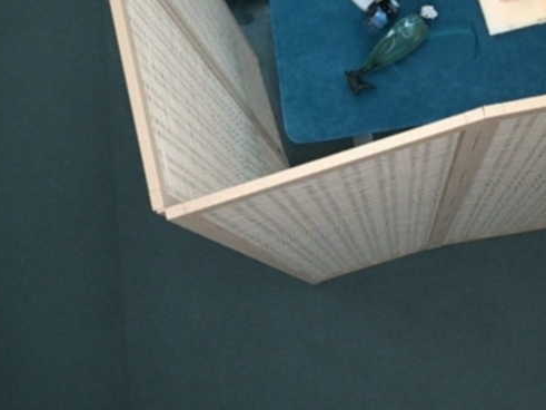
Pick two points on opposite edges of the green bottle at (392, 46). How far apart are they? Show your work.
Actual size ≈ 8.4 cm
Edges: (382, 36), (402, 56)
Apparent size = √((402 − 382)² + (56 − 36)²) = 28 px
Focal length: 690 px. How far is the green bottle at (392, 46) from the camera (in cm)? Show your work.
Depth = focal length × actual size / apparent size = 690 × 8.4 / 28 = 207.0 cm
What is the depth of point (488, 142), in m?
1.162
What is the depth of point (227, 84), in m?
1.939
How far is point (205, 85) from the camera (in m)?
1.672
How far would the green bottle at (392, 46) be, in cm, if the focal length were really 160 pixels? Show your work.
Depth = focal length × actual size / apparent size = 160 × 8.4 / 28 = 48.0 cm
